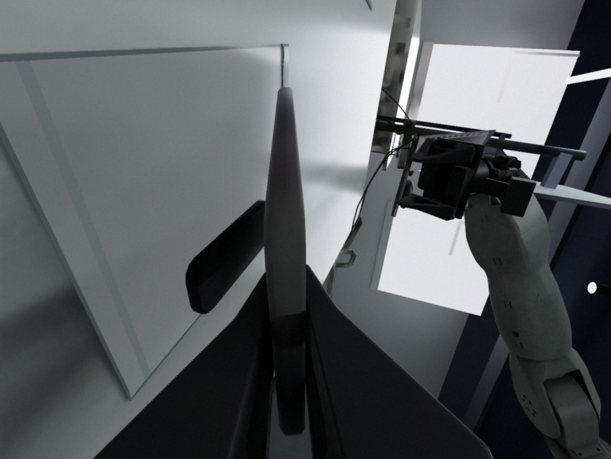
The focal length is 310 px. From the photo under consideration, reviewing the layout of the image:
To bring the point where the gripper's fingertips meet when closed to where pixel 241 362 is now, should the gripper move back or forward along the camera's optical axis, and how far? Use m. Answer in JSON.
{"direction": "back", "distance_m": 0.053}

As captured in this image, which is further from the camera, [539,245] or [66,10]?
[539,245]

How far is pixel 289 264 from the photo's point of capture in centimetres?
6.6

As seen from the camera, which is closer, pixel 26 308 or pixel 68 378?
pixel 26 308

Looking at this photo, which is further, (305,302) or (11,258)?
(11,258)

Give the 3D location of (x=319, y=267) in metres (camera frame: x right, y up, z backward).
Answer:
(0.028, -0.078, -0.644)

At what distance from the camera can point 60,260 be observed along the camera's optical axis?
0.405 feet

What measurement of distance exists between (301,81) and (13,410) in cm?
33.2

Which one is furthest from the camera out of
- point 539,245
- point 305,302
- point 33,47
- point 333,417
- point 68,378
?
point 539,245

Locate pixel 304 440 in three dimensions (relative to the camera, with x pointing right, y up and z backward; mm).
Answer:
(-6, -988, -1445)

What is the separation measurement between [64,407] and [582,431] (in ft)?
2.374

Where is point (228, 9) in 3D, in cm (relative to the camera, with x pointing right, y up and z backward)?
(-4.8, 13.6, -19.1)

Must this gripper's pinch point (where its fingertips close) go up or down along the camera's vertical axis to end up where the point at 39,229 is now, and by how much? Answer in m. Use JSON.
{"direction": "up", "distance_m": 0.018}

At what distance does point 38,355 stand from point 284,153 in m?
0.127

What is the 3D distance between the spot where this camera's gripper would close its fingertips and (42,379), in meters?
0.111

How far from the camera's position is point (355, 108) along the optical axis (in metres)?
0.673

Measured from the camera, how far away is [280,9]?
25.6 centimetres

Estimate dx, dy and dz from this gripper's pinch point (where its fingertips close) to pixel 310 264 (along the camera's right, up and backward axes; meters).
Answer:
(0.016, -0.044, -0.447)

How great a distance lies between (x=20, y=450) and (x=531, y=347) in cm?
62.8

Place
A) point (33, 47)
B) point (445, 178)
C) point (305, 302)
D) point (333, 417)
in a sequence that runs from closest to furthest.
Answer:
point (333, 417), point (305, 302), point (33, 47), point (445, 178)

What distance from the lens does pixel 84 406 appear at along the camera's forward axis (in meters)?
0.149

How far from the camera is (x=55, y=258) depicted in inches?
4.78

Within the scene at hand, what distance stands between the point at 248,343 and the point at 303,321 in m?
0.016

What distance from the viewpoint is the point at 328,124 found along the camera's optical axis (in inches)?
18.80

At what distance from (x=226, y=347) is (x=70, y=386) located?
125 mm

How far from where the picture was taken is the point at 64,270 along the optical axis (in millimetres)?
126

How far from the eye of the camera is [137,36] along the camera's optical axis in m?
0.136
